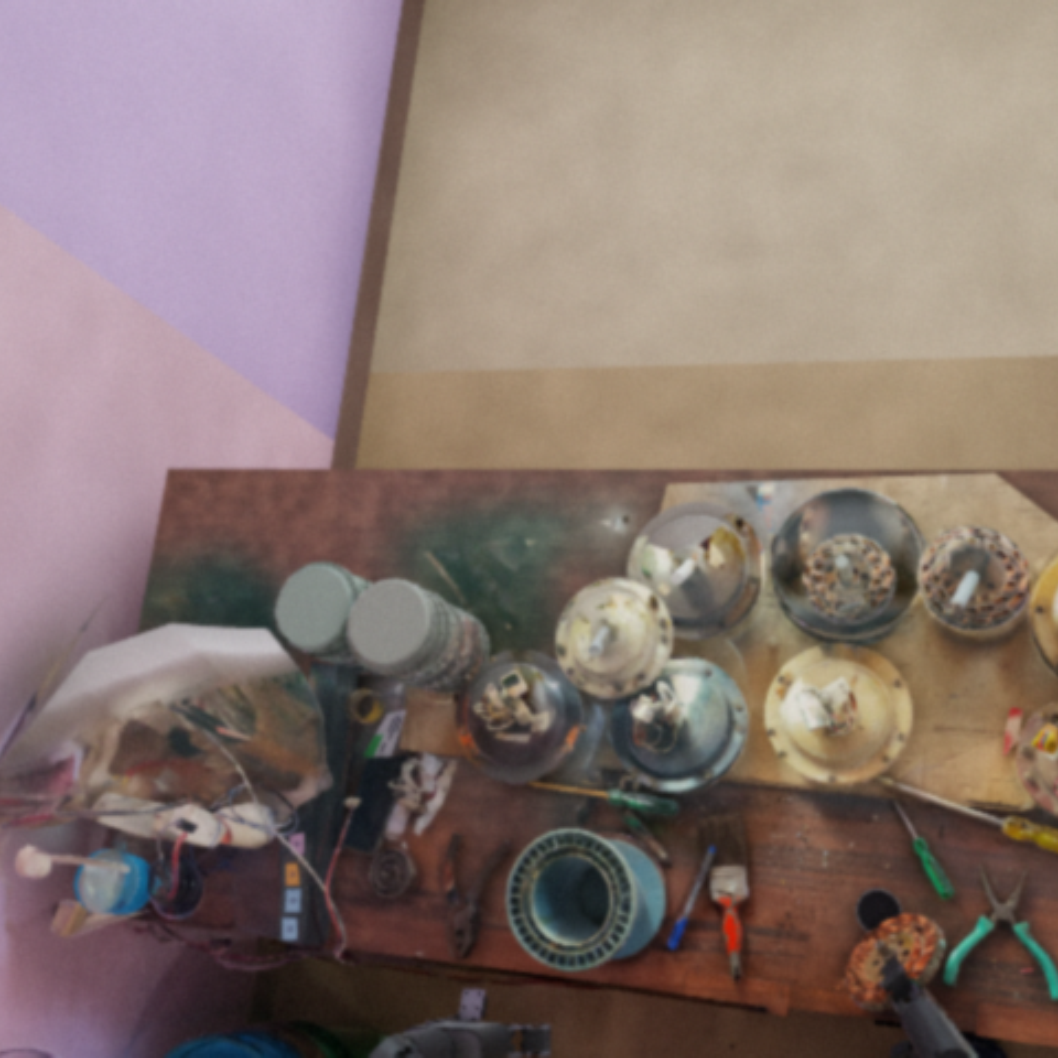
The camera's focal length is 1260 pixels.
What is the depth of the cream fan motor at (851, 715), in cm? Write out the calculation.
Actual size ≈ 18.2 cm
Opposite edges: (764, 715), (912, 715)
Size in pixels = 912 − 764 = 148 px
Depth = focal length × actual size ÷ size in pixels = 1260 × 18.2 ÷ 148 = 154.9 cm
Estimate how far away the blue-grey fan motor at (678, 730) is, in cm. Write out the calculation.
Actual size ≈ 18.3 cm
Opposite edges: (626, 771), (738, 686)
Size in pixels = √((738 − 626)² + (771 − 686)²) = 141 px
Depth = focal length × actual size ÷ size in pixels = 1260 × 18.3 ÷ 141 = 163.5 cm
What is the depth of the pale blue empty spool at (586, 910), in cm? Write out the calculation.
Actual size ≈ 15.8 cm
Opposite edges: (586, 831), (586, 969)
Size in pixels = 969 − 831 = 138 px
Depth = focal length × actual size ÷ size in pixels = 1260 × 15.8 ÷ 138 = 144.3 cm
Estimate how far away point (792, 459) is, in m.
2.545
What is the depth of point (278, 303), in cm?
255.5
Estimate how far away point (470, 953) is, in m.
1.696
